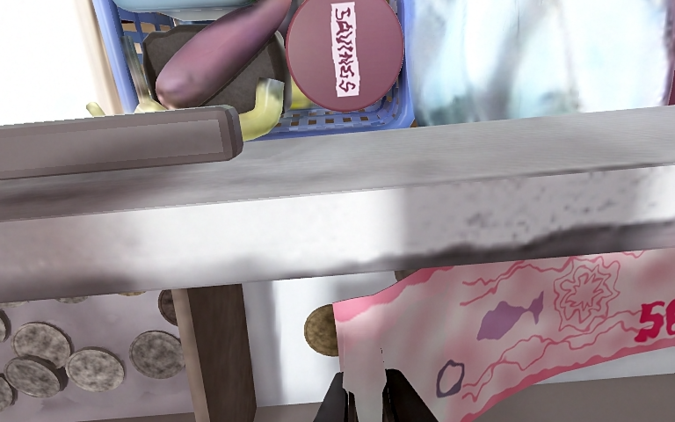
fingertip approach offset of the loose coin at (34, 339)	2.4 inches
end effector lateral offset to the loose coin at (34, 339)	5.1 inches left
